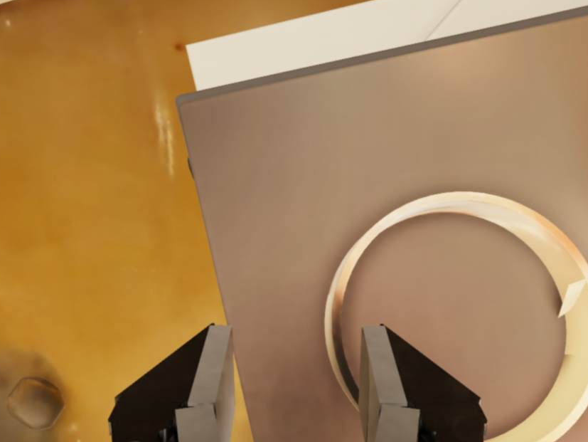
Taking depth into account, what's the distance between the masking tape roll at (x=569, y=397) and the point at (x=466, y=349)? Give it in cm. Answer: Around 4.1 centimetres
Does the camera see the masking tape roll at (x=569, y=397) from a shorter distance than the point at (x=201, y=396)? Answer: No
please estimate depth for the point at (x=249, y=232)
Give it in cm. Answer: Around 25.4 centimetres
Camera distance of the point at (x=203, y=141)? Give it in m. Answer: Around 0.261 metres
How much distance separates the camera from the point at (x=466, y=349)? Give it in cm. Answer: Around 24.6 centimetres
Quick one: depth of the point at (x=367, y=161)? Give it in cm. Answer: Around 25.9 centimetres
